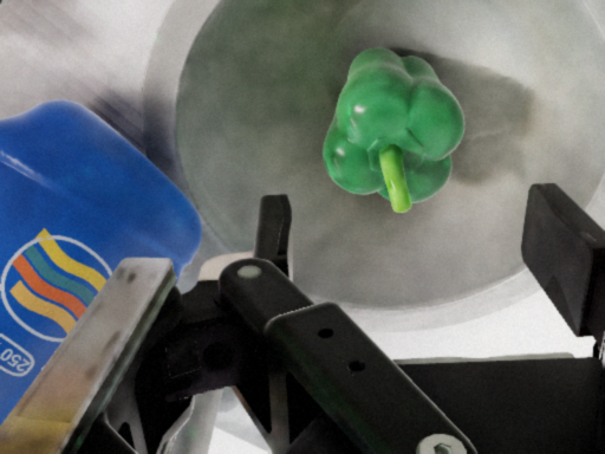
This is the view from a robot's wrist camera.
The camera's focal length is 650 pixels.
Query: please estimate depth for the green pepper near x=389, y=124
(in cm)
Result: 21.2 cm
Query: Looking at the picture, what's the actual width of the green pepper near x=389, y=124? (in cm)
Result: 4.2 cm
